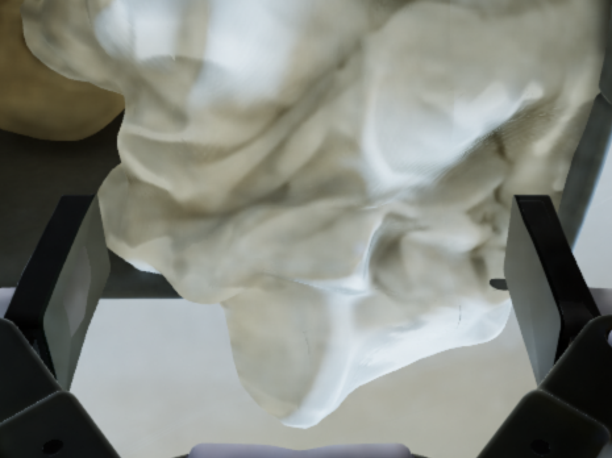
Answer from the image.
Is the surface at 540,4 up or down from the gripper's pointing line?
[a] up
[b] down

a

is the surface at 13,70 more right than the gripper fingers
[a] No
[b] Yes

a

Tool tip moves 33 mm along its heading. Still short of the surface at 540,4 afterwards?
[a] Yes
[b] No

a

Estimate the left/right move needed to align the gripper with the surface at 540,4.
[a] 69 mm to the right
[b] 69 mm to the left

a

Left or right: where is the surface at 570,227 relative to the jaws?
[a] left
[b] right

b

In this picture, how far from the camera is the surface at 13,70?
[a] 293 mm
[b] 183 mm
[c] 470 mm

a

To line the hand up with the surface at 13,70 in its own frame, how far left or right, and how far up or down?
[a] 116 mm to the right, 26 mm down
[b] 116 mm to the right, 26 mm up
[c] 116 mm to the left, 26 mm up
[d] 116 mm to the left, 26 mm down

d

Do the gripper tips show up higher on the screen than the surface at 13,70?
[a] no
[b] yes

a

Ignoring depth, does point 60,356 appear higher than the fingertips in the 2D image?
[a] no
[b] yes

a

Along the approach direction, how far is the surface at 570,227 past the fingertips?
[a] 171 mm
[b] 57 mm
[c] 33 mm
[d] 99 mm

b

